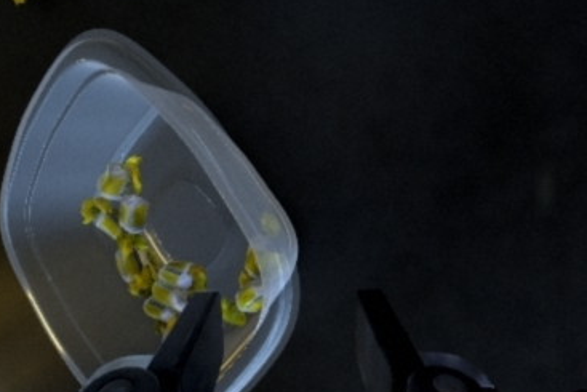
State the lateral offset of the sweet at (192,274) with respect to the gripper tips. (in inches) No need to be exact.
Answer: 2 left
Relative to the TCP, is the candy at (115,176) off to the right?
Answer: no
Along the gripper's pointing direction, how far is the fingertip plane from the sweet at (192,274) in inches? No need to be exact.
Answer: 4
Tell me which way, left or right, the TCP should go for the point at (274,380).
Answer: left
Point the gripper at the candy at (115,176): going by the camera picture, up or down?
Answer: up
How far forward along the tool axis does the candy at (115,176) sit relative to the gripper's fingertips in inches? No need to be exact.
Answer: 5
